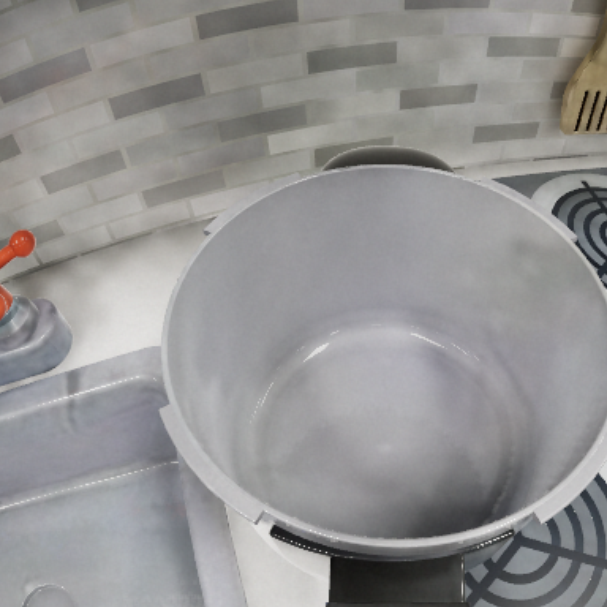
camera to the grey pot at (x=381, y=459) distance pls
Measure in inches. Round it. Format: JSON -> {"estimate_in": 8}
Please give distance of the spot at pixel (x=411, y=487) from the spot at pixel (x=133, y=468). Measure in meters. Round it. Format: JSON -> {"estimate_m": 0.16}
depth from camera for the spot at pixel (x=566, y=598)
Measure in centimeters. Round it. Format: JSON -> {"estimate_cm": 15}
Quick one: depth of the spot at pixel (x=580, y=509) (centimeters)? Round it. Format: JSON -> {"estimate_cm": 17}
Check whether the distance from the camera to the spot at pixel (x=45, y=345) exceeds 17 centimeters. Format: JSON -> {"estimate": true}
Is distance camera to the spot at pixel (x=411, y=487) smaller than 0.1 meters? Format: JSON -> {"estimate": false}
